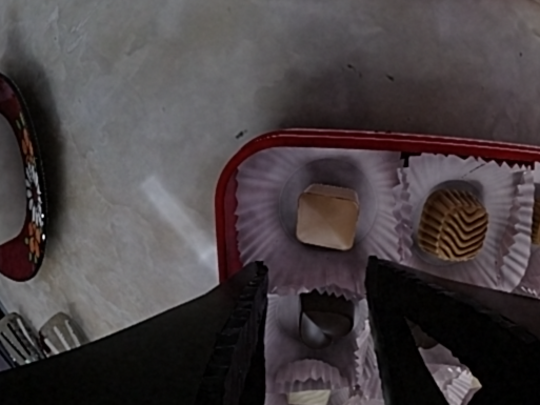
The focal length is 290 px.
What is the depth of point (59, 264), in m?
0.161
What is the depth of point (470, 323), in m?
0.033
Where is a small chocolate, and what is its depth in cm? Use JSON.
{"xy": [324, 206], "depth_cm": 10.8}
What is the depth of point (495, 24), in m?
0.105
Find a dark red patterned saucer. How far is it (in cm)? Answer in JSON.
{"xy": [21, 254], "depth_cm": 14.9}
